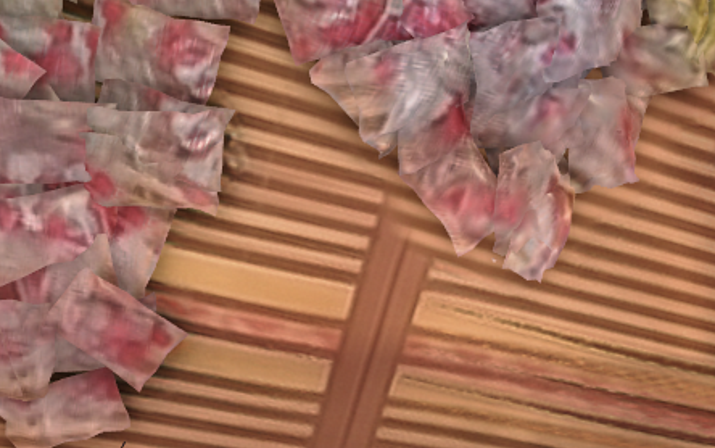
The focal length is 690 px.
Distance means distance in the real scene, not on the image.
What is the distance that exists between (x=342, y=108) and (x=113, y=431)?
0.148 metres

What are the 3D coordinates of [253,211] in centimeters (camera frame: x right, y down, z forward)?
(-3.8, -0.4, 25.3)

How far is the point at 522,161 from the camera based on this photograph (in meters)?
0.255

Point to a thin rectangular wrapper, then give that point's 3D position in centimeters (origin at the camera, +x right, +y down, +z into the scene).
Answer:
(44, 229), at (-10.0, 0.2, 21.5)

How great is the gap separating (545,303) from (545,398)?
0.140 feet

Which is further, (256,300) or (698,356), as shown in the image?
(698,356)

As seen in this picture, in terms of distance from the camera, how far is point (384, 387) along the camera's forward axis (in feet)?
0.909

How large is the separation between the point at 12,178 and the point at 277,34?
99mm

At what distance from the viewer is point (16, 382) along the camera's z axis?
0.233 metres

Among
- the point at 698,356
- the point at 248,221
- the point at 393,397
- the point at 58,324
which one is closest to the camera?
the point at 58,324

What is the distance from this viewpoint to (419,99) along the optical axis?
24.2cm

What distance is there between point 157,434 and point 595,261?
0.187 meters

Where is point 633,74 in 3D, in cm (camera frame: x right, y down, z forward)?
(10.0, -5.4, 26.2)

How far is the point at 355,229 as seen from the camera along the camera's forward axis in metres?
0.262

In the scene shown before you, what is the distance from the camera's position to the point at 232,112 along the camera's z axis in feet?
0.776

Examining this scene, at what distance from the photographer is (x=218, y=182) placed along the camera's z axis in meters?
0.233

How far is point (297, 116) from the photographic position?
0.814 feet

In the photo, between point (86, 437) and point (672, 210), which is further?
point (672, 210)
